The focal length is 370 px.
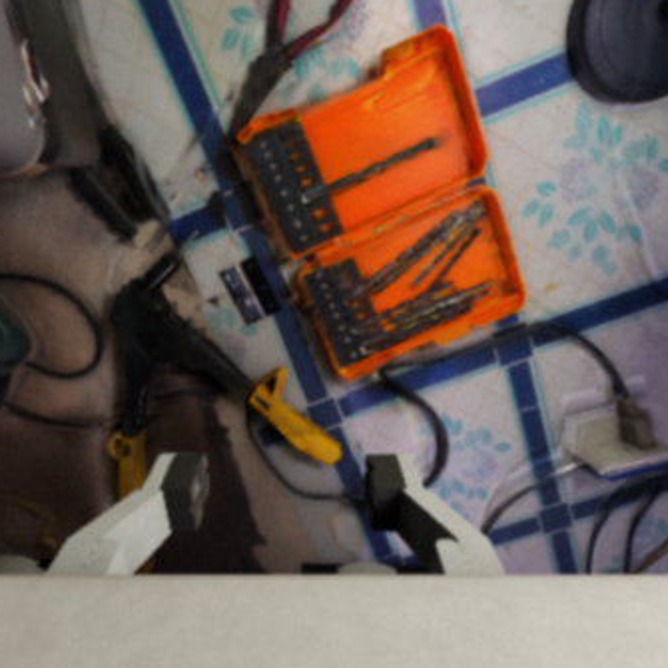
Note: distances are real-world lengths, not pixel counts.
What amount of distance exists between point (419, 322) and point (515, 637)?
34.6 cm

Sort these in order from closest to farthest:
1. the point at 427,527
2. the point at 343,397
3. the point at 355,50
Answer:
the point at 427,527 < the point at 355,50 < the point at 343,397

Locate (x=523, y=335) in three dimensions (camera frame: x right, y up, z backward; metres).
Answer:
(0.203, -0.001, -0.427)

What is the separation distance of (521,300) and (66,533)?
61.0 centimetres

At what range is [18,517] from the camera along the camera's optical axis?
436 millimetres

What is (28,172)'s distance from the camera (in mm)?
238

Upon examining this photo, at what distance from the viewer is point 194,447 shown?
16.93 inches

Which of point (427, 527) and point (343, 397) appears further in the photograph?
point (343, 397)

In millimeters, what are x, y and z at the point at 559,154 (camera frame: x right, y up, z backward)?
(213, 176, -375)

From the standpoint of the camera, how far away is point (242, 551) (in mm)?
480

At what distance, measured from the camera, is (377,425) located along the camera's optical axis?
444 mm

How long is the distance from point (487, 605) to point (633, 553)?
633 millimetres

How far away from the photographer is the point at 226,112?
0.33 meters

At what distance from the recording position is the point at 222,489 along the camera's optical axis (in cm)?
45.0

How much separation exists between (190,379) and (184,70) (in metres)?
0.30

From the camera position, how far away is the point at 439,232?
38.0cm

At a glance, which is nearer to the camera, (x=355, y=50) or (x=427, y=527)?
(x=427, y=527)
